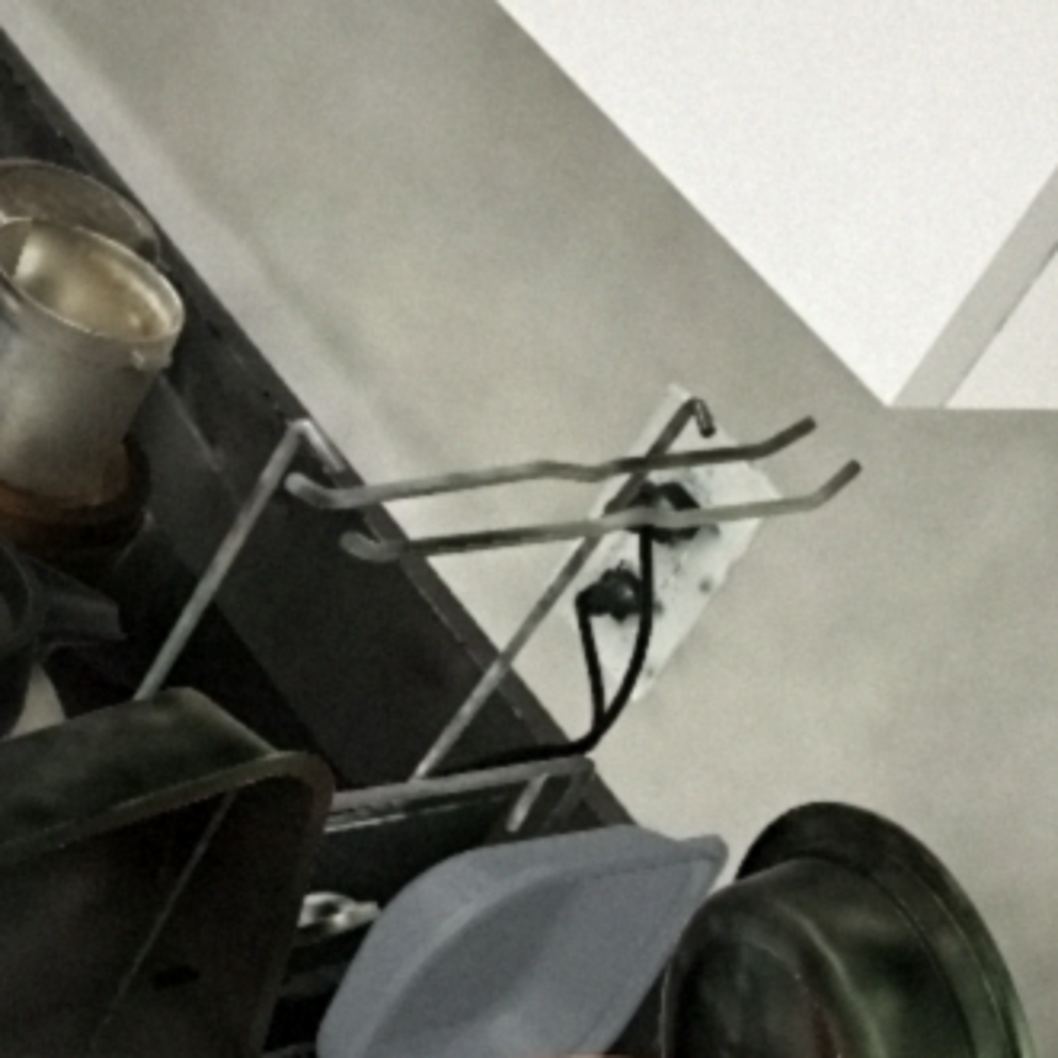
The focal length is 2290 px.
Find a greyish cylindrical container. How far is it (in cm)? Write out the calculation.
Position in the image: (78, 397)
Endpoints: (18, 485), (102, 235)
Apparent size = √((102 − 18)² + (485 − 235)²) = 264 px
Physical size ≈ 10.5 cm
Distance from the camera = focal length × physical size ÷ apparent size = 2290 × 10.5 ÷ 264 = 91.1 cm
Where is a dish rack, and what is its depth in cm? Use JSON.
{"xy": [381, 864], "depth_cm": 83.2}
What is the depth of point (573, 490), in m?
0.98
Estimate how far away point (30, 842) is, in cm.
58.2
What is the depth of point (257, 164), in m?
1.09
